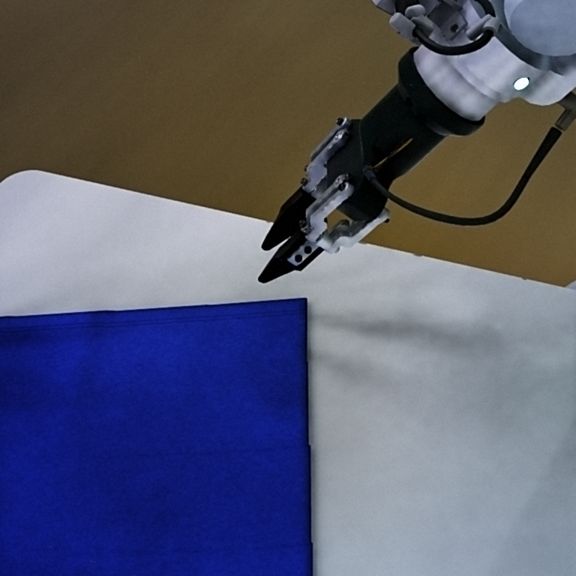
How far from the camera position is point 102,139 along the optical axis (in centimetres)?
246.4

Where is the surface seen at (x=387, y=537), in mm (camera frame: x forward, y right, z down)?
(684, 62, 154)

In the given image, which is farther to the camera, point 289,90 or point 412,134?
point 289,90

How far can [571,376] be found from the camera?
0.767 metres

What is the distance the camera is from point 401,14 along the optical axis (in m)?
0.626

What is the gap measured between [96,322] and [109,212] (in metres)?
0.152

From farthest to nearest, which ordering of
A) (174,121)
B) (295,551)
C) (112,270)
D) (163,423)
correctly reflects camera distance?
(174,121) → (112,270) → (163,423) → (295,551)

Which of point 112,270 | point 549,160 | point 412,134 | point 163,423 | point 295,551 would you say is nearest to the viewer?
point 295,551

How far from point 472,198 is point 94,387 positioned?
1.446 meters

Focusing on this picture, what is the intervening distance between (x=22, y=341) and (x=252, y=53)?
192.8 cm

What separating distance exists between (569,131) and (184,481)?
1733mm

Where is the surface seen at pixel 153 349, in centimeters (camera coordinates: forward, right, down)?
(83.1, -10.1, 4.6)

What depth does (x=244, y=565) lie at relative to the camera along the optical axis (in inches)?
26.57

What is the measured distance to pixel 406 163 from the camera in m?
0.738

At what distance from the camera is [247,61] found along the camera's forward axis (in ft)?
8.709

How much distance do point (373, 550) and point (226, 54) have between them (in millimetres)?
2153

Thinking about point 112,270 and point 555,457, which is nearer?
point 555,457

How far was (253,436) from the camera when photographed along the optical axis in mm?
753

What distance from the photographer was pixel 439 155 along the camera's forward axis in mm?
2263

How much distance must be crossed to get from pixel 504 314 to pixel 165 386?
0.256 meters

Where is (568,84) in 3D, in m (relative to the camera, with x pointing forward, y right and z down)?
(0.705, 0.179, -0.130)

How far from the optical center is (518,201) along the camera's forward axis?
211.8cm

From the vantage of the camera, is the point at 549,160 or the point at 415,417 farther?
the point at 549,160
